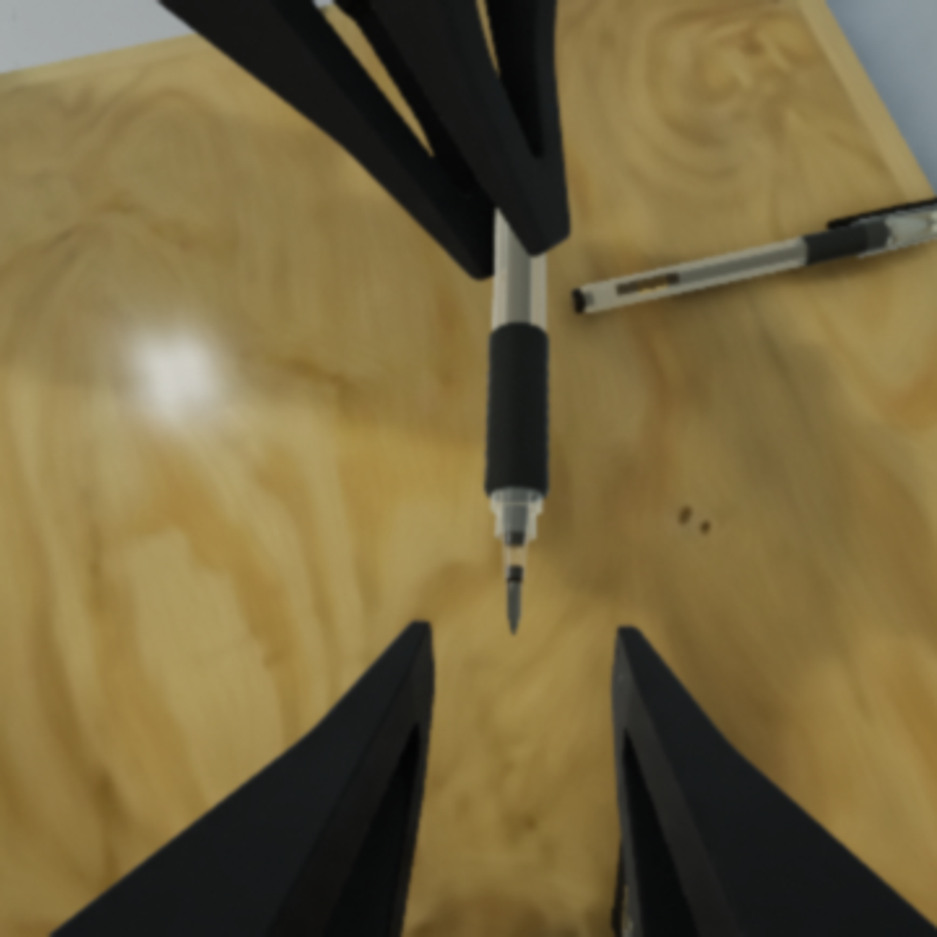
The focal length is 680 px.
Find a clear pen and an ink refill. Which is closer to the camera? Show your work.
Clear pen: pixel (612, 290), depth ≈ 23.9 cm
Ink refill: pixel (519, 540), depth ≈ 10.9 cm
Depths: 10.9 < 23.9
Answer: ink refill
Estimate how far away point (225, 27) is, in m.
0.104
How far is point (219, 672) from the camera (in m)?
0.211
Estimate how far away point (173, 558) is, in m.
0.222
